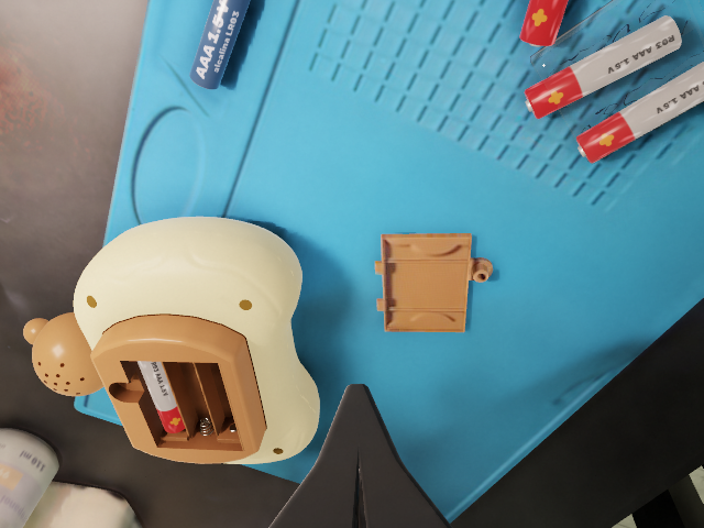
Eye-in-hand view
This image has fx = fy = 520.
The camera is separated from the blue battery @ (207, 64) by 6 inches.
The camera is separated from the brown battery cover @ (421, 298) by 9 inches.
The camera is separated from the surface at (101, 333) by 8 inches.
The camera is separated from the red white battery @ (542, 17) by 6 inches.
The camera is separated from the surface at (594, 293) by 8 inches.
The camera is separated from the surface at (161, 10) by 6 inches.
